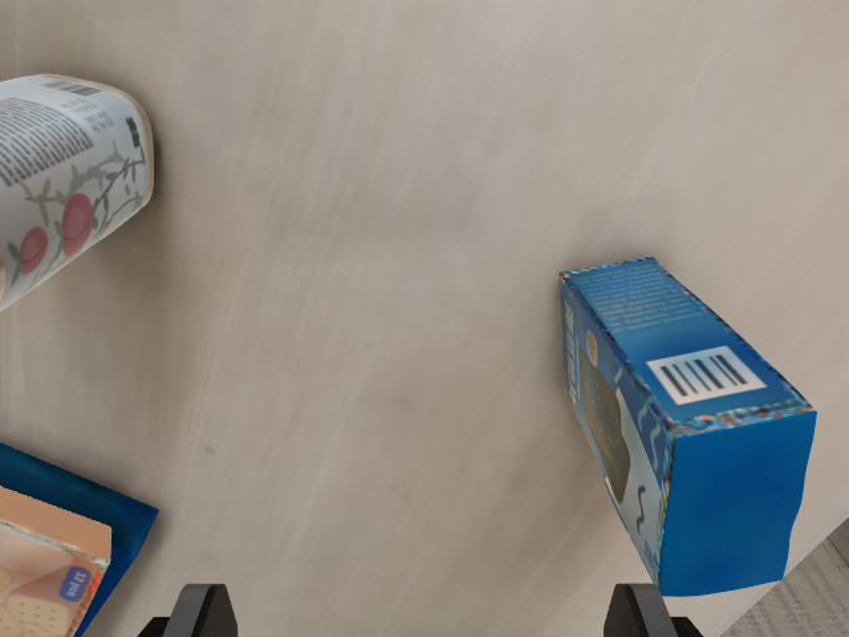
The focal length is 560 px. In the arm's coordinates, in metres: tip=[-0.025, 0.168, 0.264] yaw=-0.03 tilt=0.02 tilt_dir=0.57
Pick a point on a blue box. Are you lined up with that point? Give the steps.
Blue box: pixel (714, 503)
Spot straight below the gripper: (416, 235)
Gap right in the image ≈ 0.104 m
Gap up in the image ≈ -0.047 m
Image right, in the arm's axes = (cos(yaw), sin(yaw)) = (cos(-0.03), sin(-0.03)) = (1.000, -0.030)
Image up, in the arm's axes = (-sin(yaw), cos(yaw)) = (0.030, 1.000)
Move = gap right × image right + gap up × image up = 0.104 × (1.000, -0.030) + (-0.047) × (0.030, 1.000) = (0.103, -0.050) m
Target = tip + move = (-0.025, 0.168) + (0.103, -0.050) = (0.078, 0.118) m
Distance to move = √(0.103² + (-0.050)²) = 0.114 m
Lined up (within 0.02 m)? 0.114 ≥ 0.02, so no
